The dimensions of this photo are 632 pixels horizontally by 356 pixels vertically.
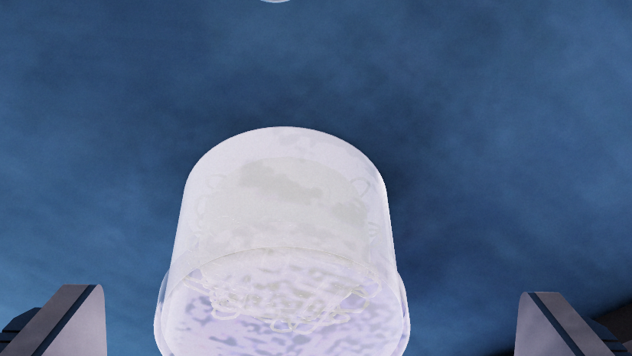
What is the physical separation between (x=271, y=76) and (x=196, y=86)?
1.9 cm

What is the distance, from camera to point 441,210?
207 millimetres

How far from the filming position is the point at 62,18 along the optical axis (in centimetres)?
16.5

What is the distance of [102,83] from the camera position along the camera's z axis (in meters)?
0.18

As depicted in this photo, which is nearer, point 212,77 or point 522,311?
point 522,311

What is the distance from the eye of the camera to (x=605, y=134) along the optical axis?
0.19 meters

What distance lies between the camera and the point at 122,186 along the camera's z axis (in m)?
0.20

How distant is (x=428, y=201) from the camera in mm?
204

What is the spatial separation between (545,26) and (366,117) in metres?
0.05

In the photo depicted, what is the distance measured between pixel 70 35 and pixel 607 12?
0.12 metres

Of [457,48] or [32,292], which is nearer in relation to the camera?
[457,48]

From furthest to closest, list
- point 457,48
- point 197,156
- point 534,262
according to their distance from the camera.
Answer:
1. point 534,262
2. point 197,156
3. point 457,48

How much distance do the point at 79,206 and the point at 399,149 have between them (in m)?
0.09

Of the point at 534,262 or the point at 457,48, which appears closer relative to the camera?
the point at 457,48

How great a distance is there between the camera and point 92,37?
0.17 metres

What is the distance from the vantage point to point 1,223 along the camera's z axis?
0.21m

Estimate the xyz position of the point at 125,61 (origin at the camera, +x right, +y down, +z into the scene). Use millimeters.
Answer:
(-46, -28, 172)

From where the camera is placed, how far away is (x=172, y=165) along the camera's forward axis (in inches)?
7.63

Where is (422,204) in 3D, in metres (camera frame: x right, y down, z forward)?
(0.031, 0.007, 0.205)

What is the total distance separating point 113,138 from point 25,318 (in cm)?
6.5

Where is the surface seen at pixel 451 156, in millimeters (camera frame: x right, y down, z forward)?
(37, -6, 193)

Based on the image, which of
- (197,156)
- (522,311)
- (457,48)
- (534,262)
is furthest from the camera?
(534,262)

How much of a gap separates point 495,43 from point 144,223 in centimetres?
11.0
